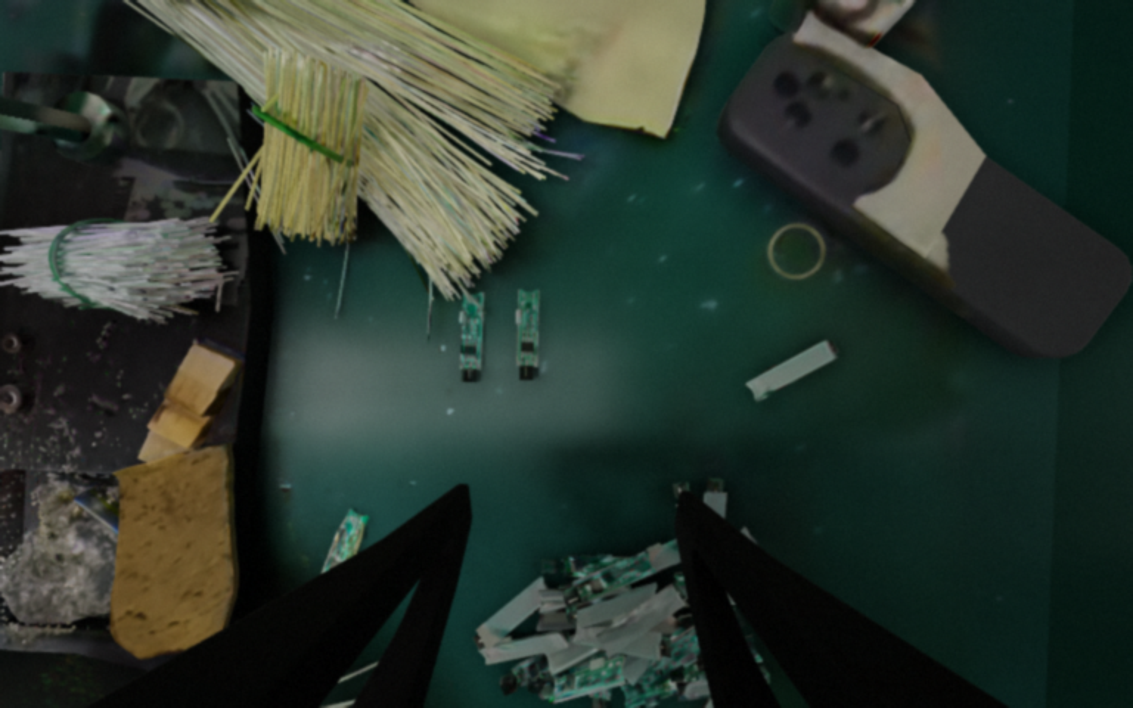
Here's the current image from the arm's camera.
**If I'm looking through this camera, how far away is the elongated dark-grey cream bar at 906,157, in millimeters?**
126 millimeters.

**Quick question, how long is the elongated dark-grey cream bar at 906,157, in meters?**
0.16 meters.

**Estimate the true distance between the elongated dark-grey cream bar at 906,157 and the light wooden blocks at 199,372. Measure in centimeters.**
27 centimeters.

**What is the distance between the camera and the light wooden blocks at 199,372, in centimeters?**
13 centimeters.

